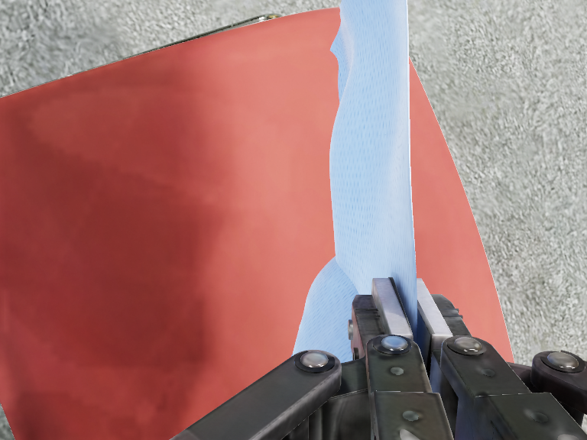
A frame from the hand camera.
closer: point (297, 131) or point (431, 8)	point (297, 131)
closer: point (69, 101) or point (351, 333)	point (351, 333)
closer: point (306, 181) or point (348, 30)	point (348, 30)
point (5, 216) z-depth	0.426 meters
estimated 3D distance, point (5, 216) to point (297, 131)	0.240 meters
real distance point (69, 101) to point (348, 30)	0.257 meters
